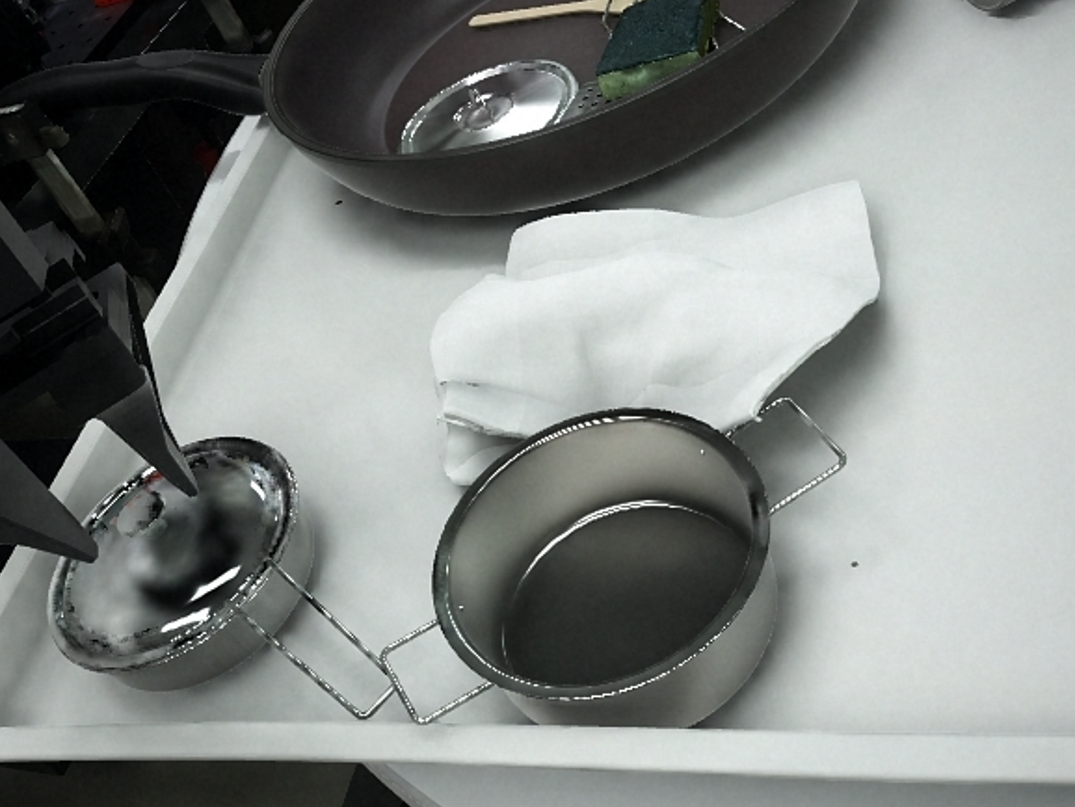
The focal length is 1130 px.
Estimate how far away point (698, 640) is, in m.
0.28
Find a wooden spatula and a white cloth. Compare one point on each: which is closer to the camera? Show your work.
Wooden spatula: pixel (597, 6), depth ≈ 60.7 cm
White cloth: pixel (544, 344), depth ≈ 38.0 cm
Comparison: 38.0 < 60.7
Answer: white cloth
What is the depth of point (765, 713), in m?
0.31
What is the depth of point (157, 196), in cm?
82.0
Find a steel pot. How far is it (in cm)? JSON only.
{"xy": [640, 514], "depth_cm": 36.7}
